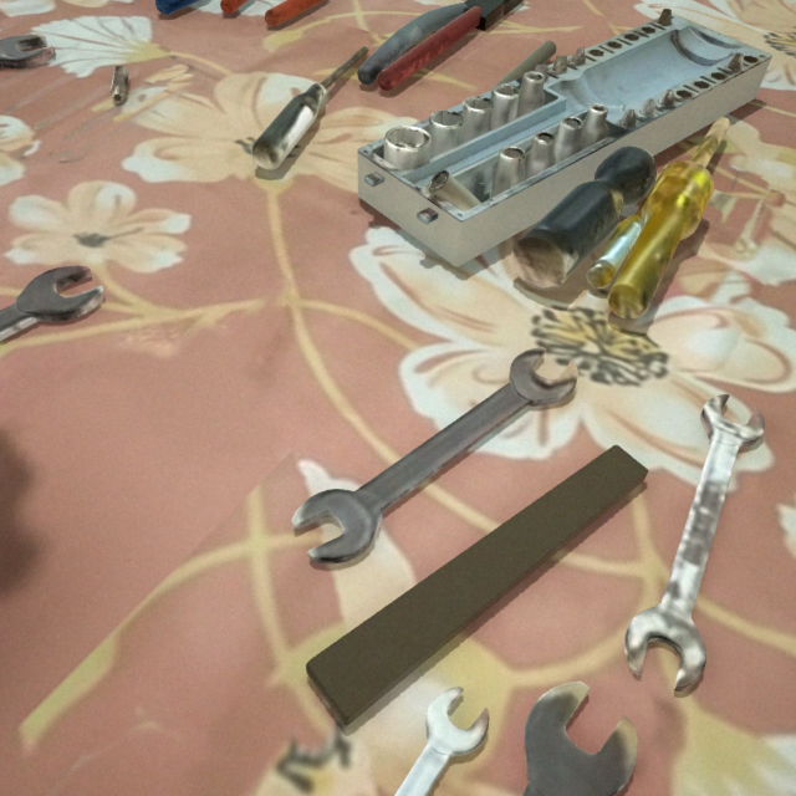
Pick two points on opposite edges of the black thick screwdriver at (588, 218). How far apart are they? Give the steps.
Real size ≈ 2.1 cm
Edges: (566, 196), (606, 236)
Size in the image = √((606 − 566)² + (236 − 196)²) = 57 px
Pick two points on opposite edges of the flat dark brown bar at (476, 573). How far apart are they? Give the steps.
Real size ≈ 1.5 cm
Edges: (459, 553), (498, 600)
Size in the image = √((498 − 459)² + (600 − 553)²) = 61 px
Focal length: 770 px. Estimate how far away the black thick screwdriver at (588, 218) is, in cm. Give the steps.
Depth = focal length × real size / size in the image = 770 × 2.1 / 57 = 28.4 cm
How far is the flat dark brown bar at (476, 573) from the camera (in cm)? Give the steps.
Depth = focal length × real size / size in the image = 770 × 1.5 / 61 = 18.9 cm
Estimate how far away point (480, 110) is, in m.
0.306
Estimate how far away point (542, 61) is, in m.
0.384
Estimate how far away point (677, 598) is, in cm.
19.8
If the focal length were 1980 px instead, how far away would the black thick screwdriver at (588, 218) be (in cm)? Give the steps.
Depth = focal length × real size / size in the image = 1980 × 2.1 / 57 = 72.9 cm
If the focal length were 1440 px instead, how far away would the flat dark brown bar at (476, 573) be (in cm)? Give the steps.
Depth = focal length × real size / size in the image = 1440 × 1.5 / 61 = 35.4 cm
